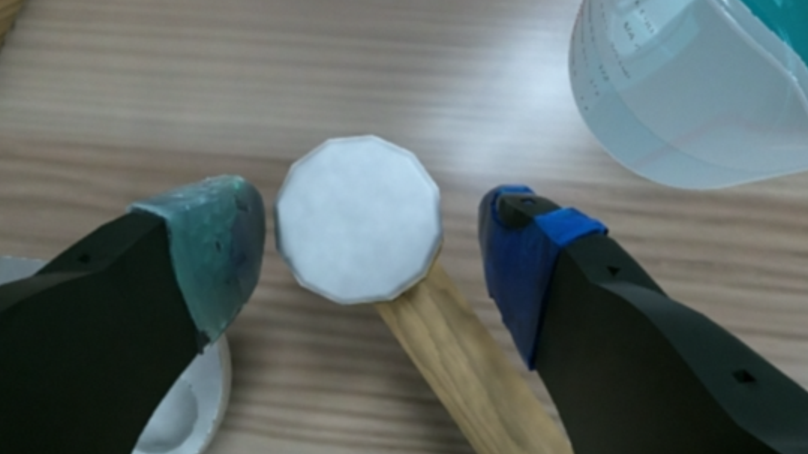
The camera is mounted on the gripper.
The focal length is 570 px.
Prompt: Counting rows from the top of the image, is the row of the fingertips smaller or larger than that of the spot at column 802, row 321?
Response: Smaller

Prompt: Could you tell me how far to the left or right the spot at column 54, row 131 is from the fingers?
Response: 10.1 cm to the left

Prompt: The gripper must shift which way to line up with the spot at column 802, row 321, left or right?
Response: Right

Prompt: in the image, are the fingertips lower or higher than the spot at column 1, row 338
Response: Higher

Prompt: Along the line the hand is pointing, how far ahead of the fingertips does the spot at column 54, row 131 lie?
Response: 5.1 cm

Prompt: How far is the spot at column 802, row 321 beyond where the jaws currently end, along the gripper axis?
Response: 1.2 cm

